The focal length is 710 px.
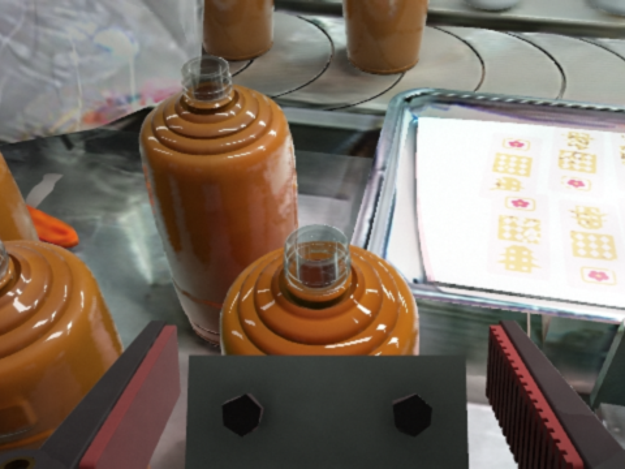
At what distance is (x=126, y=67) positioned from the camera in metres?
0.542

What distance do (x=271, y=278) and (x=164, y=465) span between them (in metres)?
0.186

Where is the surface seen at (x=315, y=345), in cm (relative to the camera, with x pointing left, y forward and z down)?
(-0.1, 27.0, 4.2)

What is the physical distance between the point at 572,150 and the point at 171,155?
0.335 meters

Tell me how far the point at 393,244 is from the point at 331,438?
41.9 cm

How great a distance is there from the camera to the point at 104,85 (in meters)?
0.558

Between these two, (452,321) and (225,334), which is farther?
(452,321)

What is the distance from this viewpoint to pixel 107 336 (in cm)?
31.5

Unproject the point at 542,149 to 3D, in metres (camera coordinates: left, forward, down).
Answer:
(-0.183, 0.557, -0.068)

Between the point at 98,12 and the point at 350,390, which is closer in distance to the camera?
the point at 350,390

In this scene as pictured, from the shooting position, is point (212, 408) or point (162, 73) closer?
point (212, 408)

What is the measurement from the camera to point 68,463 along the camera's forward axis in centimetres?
13.1

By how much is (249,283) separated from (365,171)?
33.7 centimetres

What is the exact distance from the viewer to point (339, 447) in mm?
67

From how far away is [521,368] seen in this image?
16.9cm

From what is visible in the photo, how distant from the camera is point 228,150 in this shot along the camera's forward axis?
371mm

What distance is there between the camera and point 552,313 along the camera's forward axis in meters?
0.401
